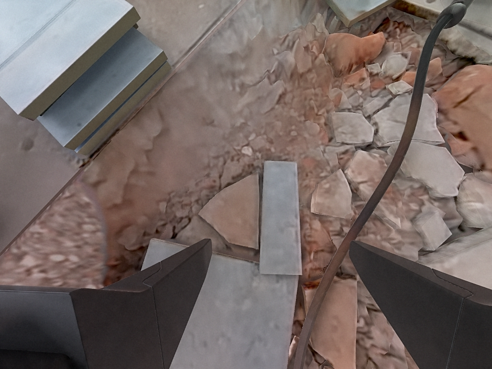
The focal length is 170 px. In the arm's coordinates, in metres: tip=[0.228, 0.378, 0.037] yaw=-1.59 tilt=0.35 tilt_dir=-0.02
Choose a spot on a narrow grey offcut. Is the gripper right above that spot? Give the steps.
Narrow grey offcut: pixel (278, 204)
Where the gripper would land: (273, 238)
Offset right in the image ≈ 0.005 m
Offset up in the image ≈ 0.028 m
Image right, in the arm's axes = (cos(yaw), sin(yaw)) = (cos(-1.59), sin(-1.59)) = (-0.019, -1.000)
Image up, in the arm's axes = (-sin(yaw), cos(yaw)) = (1.000, -0.019)
Move = offset right × image right + offset up × image up = 0.005 × (-0.019, -1.000) + 0.028 × (1.000, -0.019) = (0.028, -0.006) m
Target = tip + move = (0.228, 0.378) + (0.028, -0.006) = (0.256, 0.372) m
Length of the move = √(0.028² + (-0.006)²) = 0.029 m
Lined up (within 0.02 m)? 0.029 ≥ 0.02, so no
